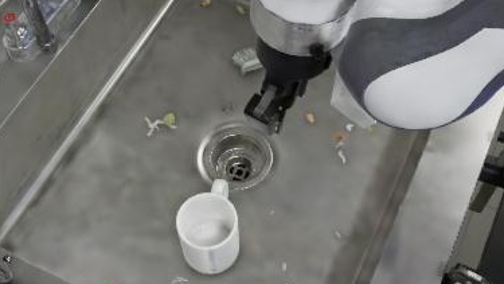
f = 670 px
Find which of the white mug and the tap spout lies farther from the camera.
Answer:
I think the white mug.
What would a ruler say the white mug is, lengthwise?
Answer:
Looks like 4.8 inches.
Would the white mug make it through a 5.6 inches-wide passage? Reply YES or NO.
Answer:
YES
